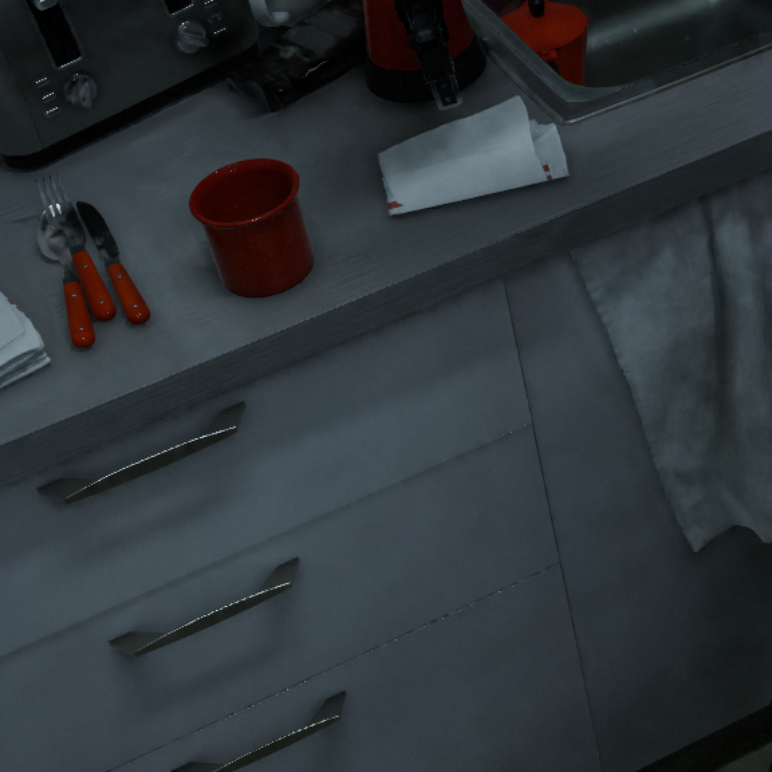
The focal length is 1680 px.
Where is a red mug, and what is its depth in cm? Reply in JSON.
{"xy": [245, 211], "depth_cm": 140.8}
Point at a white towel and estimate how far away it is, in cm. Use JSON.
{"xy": [467, 168], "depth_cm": 144.8}
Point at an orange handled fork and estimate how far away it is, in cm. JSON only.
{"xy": [109, 310], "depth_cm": 137.9}
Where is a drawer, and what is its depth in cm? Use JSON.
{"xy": [59, 709], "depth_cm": 151.1}
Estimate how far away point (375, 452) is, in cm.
149.7
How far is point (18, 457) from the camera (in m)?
1.301
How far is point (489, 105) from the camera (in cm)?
154.3
